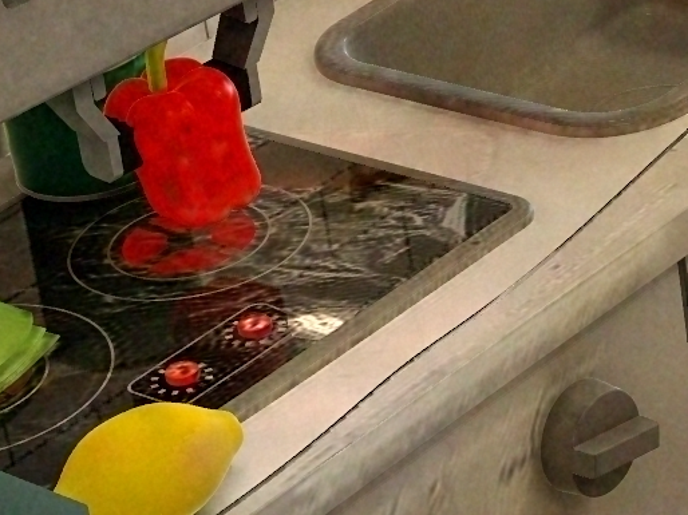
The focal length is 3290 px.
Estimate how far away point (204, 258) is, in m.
1.20
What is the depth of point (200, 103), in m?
1.17
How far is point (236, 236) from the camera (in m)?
1.21
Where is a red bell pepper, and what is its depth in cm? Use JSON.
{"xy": [190, 174], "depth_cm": 116.9}
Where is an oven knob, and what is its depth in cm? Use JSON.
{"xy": [578, 422], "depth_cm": 115.4}
